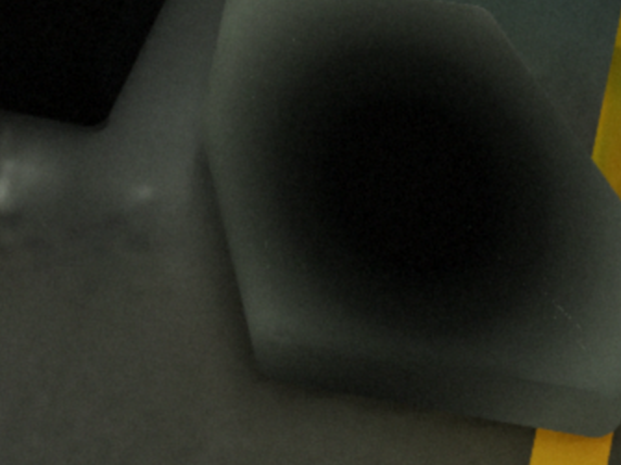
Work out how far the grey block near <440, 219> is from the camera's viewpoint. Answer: It's 77.1 cm away.
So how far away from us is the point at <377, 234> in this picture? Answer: Depth: 76.9 cm.
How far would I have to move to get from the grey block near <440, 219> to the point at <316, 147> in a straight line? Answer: Best guess: 7.9 cm.
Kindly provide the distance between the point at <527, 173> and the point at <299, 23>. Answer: It comes to 15.8 cm.
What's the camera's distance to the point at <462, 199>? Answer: Estimated at 77.6 cm.
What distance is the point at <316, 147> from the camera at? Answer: Maybe 79.7 cm.
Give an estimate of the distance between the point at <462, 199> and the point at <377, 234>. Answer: approx 4.9 cm
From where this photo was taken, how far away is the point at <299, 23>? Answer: Estimated at 83.8 cm.
